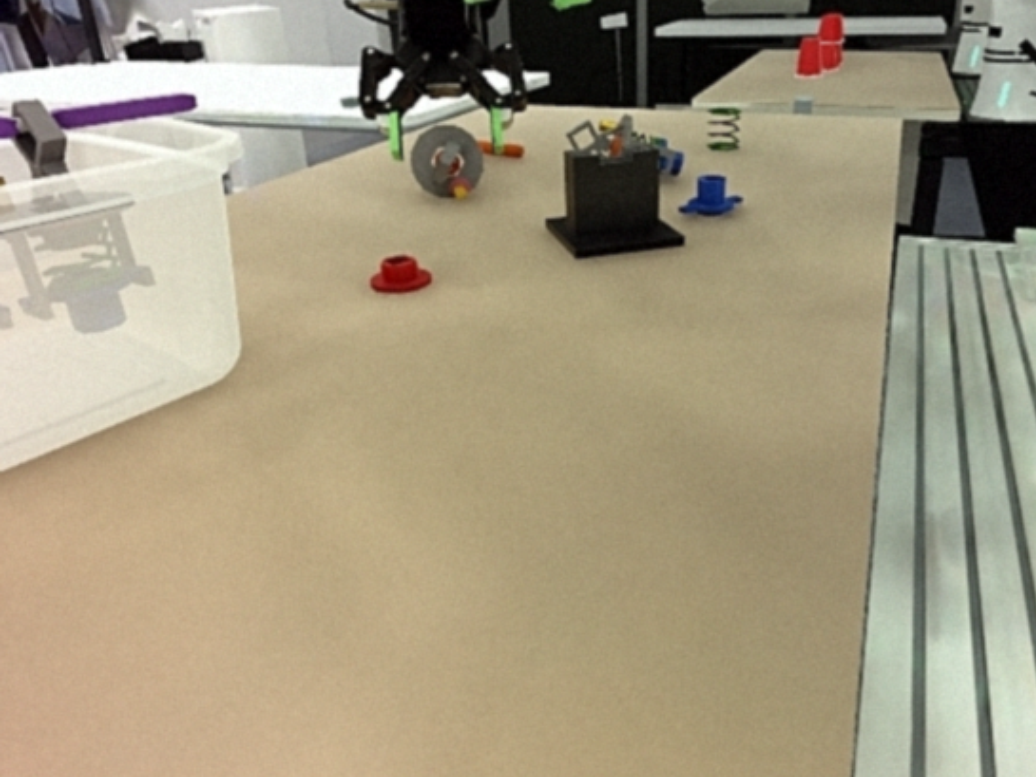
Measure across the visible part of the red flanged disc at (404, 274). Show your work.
Real span ≈ 3.7 cm
Edges: (376, 274), (431, 274)
Apparent span = 431 - 376 = 55 px
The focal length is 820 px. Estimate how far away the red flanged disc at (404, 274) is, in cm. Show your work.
Depth = focal length * real span / apparent span = 820 * 3.7 / 55 = 55.2 cm
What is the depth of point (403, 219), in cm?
68.9
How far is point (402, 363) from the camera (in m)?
0.438
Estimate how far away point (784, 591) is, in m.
0.274
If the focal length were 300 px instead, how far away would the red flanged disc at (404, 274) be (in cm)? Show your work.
Depth = focal length * real span / apparent span = 300 * 3.7 / 55 = 20.2 cm
